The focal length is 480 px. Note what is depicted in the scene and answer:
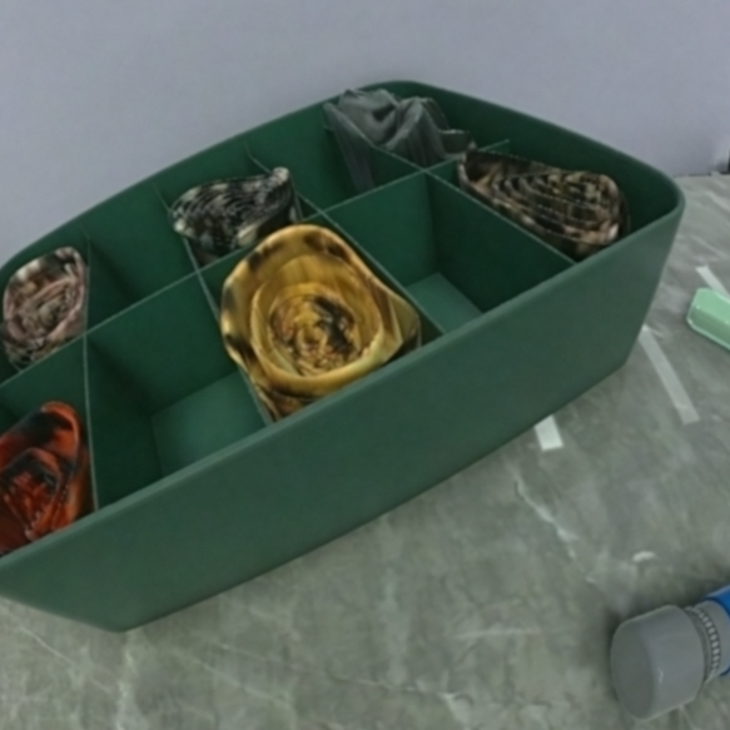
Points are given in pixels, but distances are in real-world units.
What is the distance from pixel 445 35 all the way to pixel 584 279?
0.849 ft

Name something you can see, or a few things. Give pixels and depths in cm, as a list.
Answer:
- blue grey bottle (660,661): 9.9 cm

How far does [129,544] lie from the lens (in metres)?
0.114

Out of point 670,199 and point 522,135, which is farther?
point 522,135

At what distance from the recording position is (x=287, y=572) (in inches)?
6.72

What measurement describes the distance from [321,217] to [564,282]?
0.122m

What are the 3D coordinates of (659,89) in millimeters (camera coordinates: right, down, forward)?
(266, -235, 319)

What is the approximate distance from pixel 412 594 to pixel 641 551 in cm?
8.9

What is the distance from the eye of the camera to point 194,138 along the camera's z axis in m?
0.324

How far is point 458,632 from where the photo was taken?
0.480 feet

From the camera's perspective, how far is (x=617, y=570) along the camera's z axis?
0.150 metres

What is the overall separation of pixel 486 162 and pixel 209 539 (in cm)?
21.7

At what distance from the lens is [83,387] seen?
0.202 meters

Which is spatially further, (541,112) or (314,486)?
(541,112)

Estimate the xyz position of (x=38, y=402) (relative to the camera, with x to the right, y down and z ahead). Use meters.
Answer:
(-0.156, 0.016, 0.193)

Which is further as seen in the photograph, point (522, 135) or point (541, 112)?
point (541, 112)

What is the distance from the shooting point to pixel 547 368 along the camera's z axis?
0.164m

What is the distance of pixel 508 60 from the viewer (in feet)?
1.003
